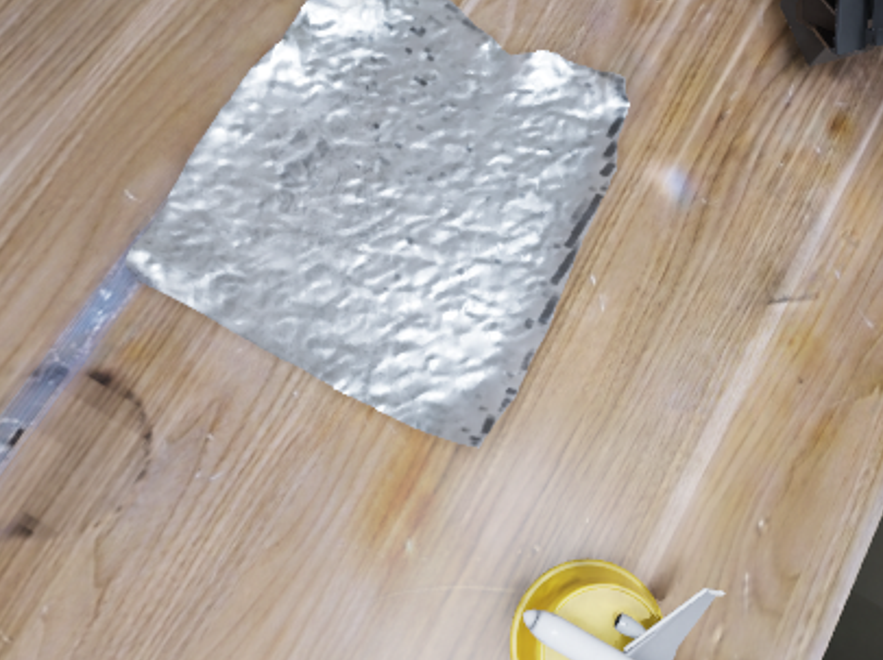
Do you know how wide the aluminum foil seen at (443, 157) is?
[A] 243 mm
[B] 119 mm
A

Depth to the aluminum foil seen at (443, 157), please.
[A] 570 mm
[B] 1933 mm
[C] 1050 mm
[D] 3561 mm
A

